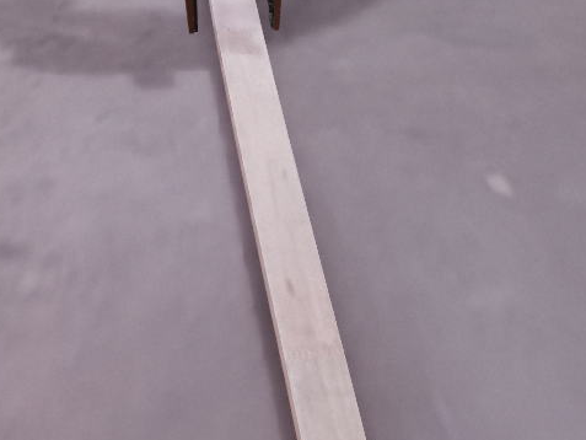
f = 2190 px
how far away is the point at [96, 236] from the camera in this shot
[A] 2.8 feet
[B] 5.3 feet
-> B
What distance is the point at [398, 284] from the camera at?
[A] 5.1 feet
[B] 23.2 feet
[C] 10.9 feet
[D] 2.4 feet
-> A
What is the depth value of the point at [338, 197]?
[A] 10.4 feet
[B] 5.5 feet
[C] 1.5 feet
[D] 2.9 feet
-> B
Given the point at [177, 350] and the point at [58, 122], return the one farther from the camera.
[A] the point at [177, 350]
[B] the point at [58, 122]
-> B
